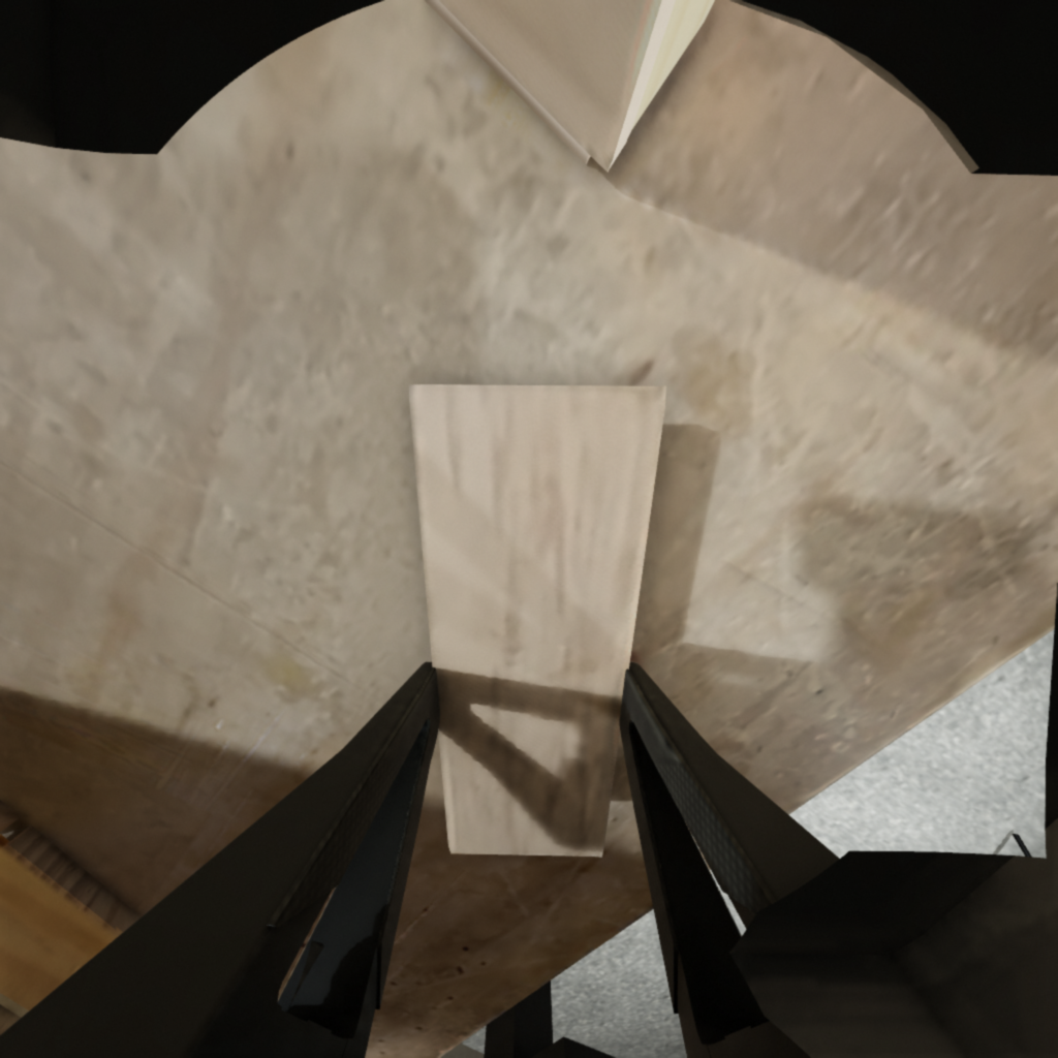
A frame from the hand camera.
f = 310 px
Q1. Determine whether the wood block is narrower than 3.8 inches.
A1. Yes

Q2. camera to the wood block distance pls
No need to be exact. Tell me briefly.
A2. About 3 inches.

